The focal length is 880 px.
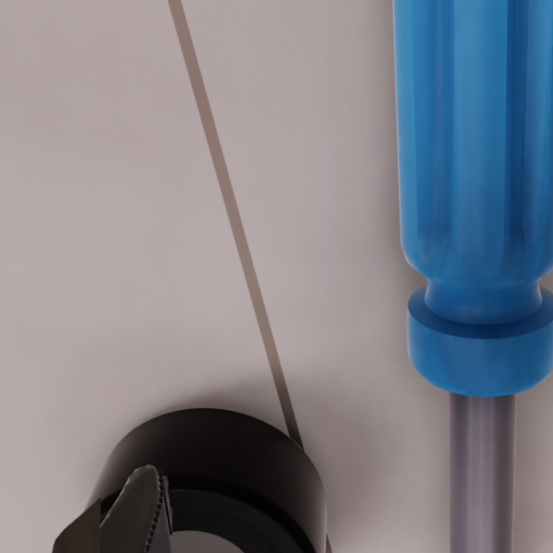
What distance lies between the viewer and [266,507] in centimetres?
14.6

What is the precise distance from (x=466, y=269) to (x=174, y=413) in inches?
2.63

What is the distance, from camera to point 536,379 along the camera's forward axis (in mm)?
132

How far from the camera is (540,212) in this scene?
12.1 centimetres

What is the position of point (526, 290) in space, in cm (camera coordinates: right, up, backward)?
(3.7, -0.2, -13.0)

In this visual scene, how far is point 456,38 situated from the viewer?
0.365ft

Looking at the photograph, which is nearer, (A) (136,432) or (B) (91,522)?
(B) (91,522)

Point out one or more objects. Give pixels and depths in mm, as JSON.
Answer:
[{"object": "blue screwdriver", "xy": [483, 201], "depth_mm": 119}]

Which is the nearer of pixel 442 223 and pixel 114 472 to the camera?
pixel 442 223

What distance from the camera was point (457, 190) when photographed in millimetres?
119

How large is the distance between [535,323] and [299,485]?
2.08 inches

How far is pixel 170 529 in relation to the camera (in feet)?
0.387

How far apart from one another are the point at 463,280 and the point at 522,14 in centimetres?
3.7

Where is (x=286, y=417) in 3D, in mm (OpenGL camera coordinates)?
(2, -27, -166)

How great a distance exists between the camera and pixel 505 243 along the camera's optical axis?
0.398 feet

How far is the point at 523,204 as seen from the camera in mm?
122

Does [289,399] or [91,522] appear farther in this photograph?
[289,399]
